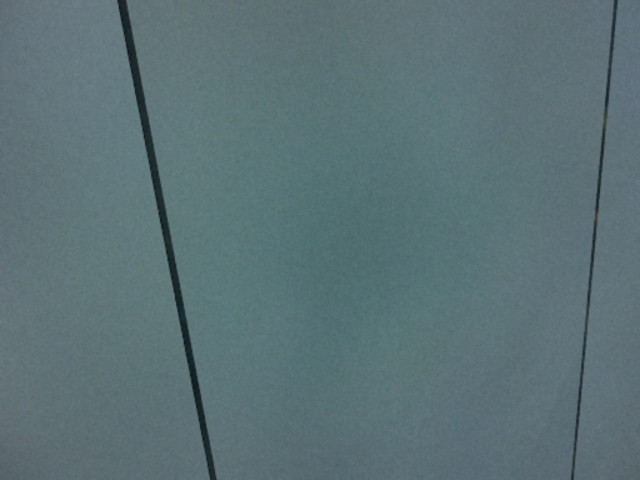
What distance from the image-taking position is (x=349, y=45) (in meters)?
0.427

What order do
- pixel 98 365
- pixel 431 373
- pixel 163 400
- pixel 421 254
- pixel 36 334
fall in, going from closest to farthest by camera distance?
pixel 36 334, pixel 98 365, pixel 163 400, pixel 421 254, pixel 431 373

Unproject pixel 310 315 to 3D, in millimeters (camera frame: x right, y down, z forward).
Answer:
(-7, 54, 479)

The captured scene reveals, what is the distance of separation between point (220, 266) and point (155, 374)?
8.1cm

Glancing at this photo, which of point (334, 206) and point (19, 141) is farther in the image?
point (334, 206)

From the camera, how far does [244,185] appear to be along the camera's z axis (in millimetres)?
420

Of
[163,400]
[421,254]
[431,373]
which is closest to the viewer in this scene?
[163,400]

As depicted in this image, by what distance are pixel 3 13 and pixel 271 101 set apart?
0.507 ft

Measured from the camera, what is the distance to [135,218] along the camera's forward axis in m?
0.390

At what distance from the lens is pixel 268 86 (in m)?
0.407

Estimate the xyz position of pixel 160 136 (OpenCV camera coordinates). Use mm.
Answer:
(-92, -59, 383)

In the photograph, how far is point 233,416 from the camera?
47.1 cm

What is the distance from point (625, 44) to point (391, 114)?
0.813 feet

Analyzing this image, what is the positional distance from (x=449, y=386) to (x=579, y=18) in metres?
0.324

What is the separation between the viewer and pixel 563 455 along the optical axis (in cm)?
72.1

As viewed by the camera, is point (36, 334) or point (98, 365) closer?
point (36, 334)

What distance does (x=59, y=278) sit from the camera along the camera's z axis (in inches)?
14.85

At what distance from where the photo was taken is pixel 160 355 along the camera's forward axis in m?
0.426

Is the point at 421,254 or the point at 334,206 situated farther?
the point at 421,254

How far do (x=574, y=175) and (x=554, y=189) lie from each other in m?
0.026

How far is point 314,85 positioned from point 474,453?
398 mm

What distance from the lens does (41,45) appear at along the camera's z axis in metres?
0.337

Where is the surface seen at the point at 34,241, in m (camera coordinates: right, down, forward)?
(-0.157, 0.001, 0.364)
